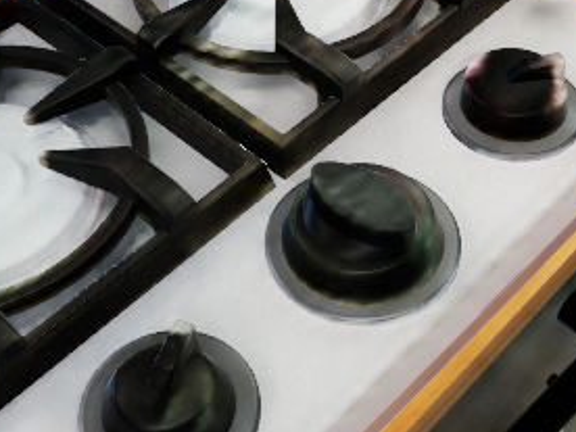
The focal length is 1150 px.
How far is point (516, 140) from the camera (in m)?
0.381
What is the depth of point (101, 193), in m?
0.371
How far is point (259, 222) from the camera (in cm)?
36.3
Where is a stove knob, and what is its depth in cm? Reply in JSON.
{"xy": [343, 255], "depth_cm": 33.5}
